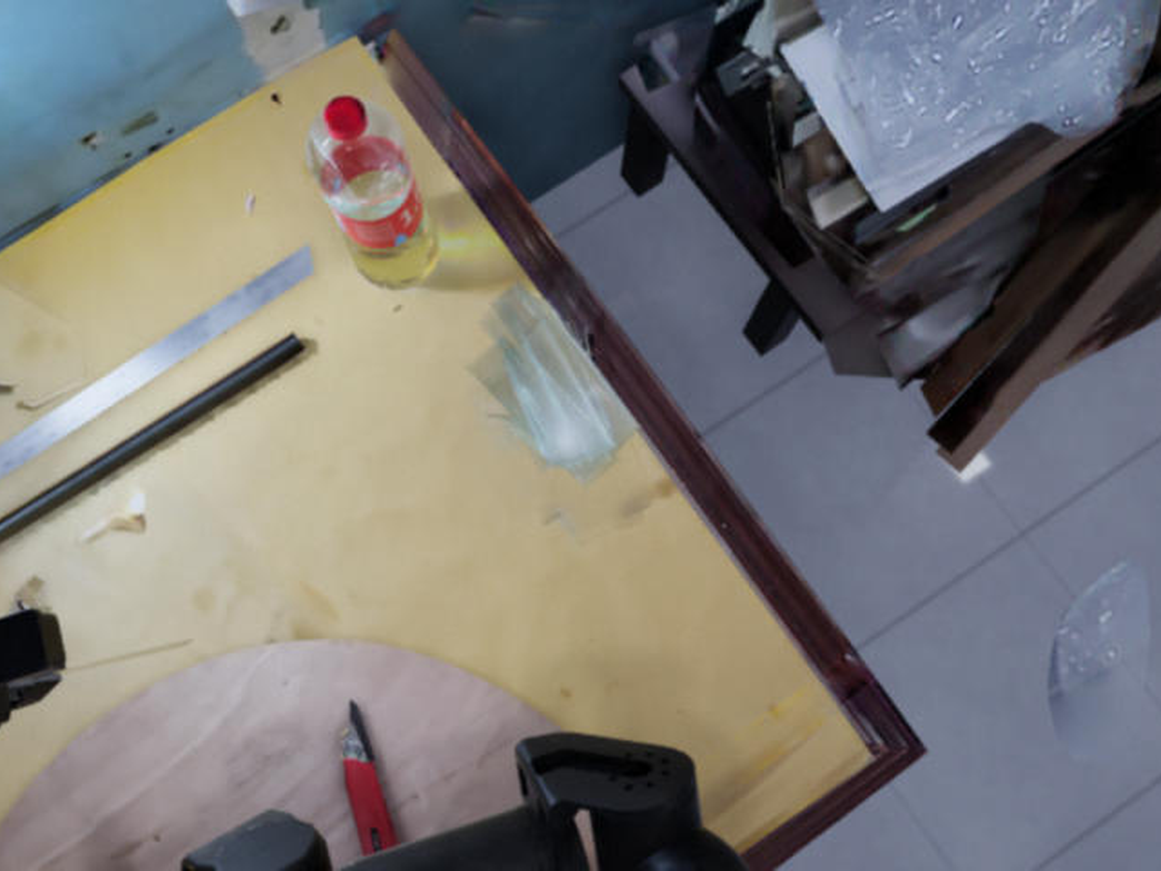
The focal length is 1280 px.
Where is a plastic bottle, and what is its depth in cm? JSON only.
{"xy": [376, 240], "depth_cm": 113.5}
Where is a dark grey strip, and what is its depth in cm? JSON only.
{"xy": [202, 407], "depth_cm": 122.3}
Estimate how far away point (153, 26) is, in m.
1.130
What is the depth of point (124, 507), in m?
1.218
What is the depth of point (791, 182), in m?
1.460
